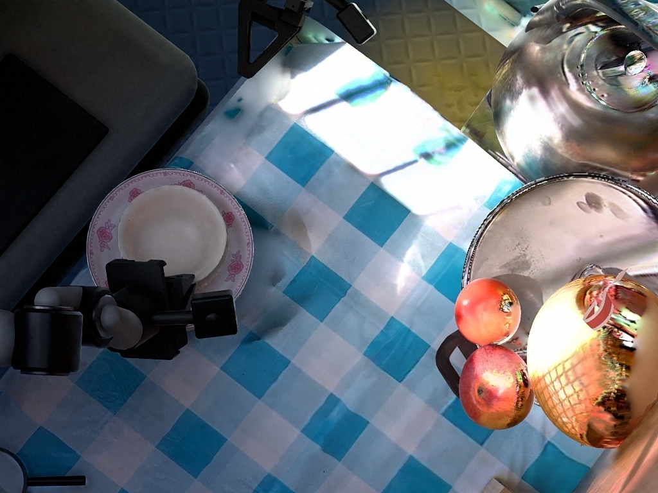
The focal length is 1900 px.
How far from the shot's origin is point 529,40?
2.094 meters

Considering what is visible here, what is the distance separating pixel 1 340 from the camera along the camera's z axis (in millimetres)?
1750

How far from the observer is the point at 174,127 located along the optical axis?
2283 mm

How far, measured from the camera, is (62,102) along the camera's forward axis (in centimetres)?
217.7

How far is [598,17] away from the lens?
207.0cm

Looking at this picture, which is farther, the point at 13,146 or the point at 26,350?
the point at 13,146

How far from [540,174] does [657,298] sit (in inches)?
10.59

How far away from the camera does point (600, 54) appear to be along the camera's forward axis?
2.049 meters

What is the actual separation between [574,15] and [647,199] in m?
0.217

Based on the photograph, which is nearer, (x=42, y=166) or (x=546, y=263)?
(x=546, y=263)

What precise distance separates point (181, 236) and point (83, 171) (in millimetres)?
189

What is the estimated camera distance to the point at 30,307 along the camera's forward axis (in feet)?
5.760

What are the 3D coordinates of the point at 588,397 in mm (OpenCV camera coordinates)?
(254, 147, 1859)

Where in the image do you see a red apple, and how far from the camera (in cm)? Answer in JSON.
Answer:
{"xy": [487, 398], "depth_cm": 192.2}

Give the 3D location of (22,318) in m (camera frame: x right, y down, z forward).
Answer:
(-0.282, 0.066, 1.748)

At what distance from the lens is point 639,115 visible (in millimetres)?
2042

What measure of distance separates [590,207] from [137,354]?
0.509 meters

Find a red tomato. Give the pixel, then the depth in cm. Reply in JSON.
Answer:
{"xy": [484, 311], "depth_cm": 194.0}

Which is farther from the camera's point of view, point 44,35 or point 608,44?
point 44,35
